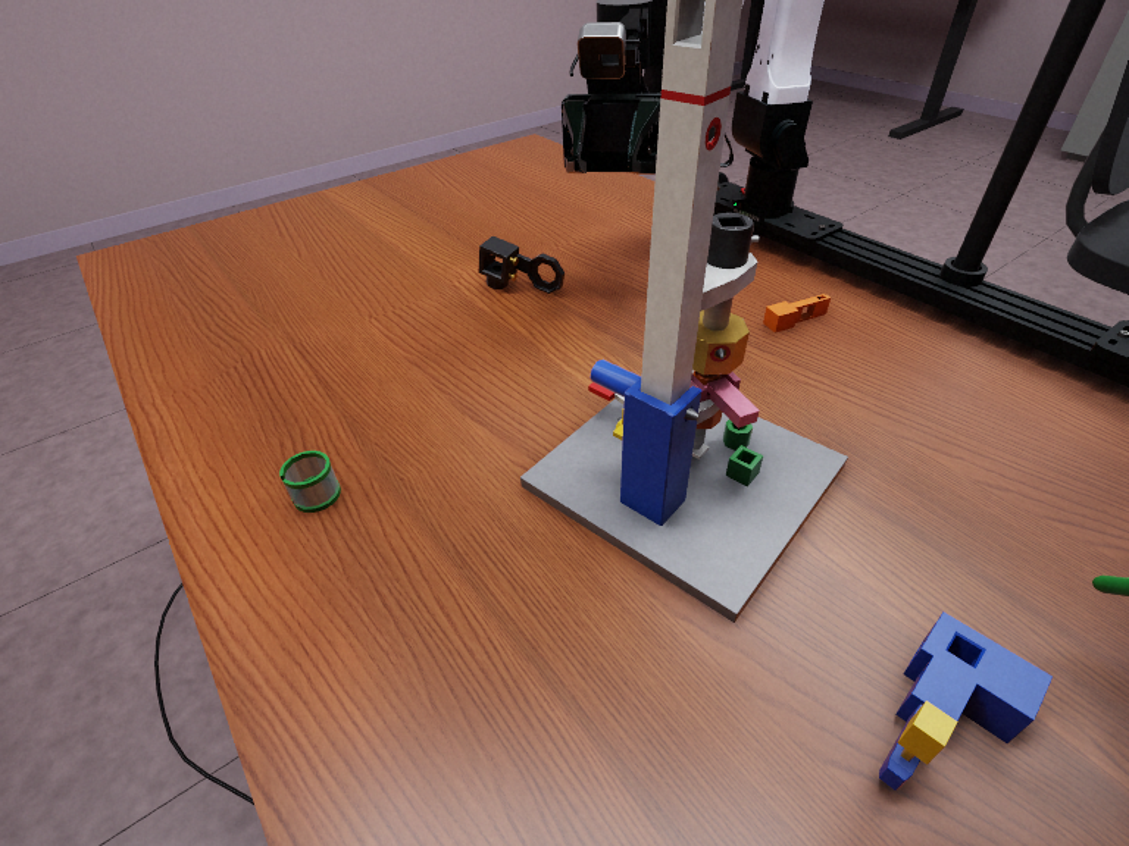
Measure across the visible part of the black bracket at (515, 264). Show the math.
Real size ≈ 10.2 cm
Edges: (479, 261), (561, 268)
Size in pixels = √((561 − 479)² + (268 − 261)²) = 82 px
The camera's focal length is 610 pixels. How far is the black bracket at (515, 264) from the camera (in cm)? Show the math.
Depth = focal length × real size / size in pixels = 610 × 10.2 / 82 = 75.9 cm
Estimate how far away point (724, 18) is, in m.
0.265
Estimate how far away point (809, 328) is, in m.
0.681
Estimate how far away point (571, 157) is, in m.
0.614
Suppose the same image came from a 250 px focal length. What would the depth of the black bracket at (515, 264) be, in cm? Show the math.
Depth = focal length × real size / size in pixels = 250 × 10.2 / 82 = 31.1 cm
